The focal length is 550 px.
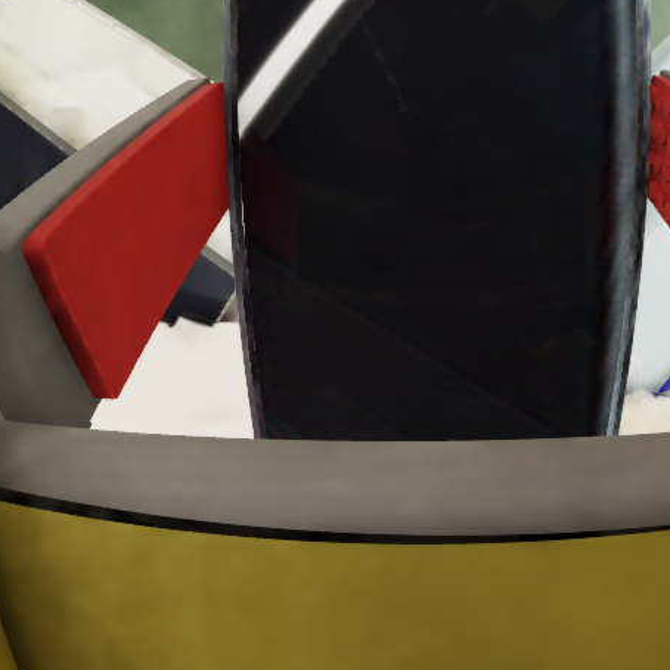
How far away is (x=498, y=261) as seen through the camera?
8.9cm

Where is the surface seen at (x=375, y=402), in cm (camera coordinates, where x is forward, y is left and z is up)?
(10.1, -0.7, -1.2)

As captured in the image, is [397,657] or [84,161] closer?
[397,657]

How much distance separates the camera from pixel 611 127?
79 mm

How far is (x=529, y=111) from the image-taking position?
0.265 ft

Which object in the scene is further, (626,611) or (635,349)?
(635,349)

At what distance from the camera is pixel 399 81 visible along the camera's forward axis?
0.273ft

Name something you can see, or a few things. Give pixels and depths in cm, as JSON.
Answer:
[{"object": "black phone", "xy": [371, 87], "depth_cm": 8.4}]

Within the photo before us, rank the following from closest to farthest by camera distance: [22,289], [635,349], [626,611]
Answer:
[626,611], [22,289], [635,349]

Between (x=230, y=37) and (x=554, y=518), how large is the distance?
93 mm

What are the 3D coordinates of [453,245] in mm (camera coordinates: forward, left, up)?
(90, -20, 15)

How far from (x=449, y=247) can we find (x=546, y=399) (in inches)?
1.31

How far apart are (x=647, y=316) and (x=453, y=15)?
0.294 m

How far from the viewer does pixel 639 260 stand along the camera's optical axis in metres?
0.085

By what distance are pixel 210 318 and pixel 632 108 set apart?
16.9 cm

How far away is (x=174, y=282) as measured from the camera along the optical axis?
76 mm

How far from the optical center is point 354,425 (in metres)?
0.103

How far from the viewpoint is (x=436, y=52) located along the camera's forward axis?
8.1cm
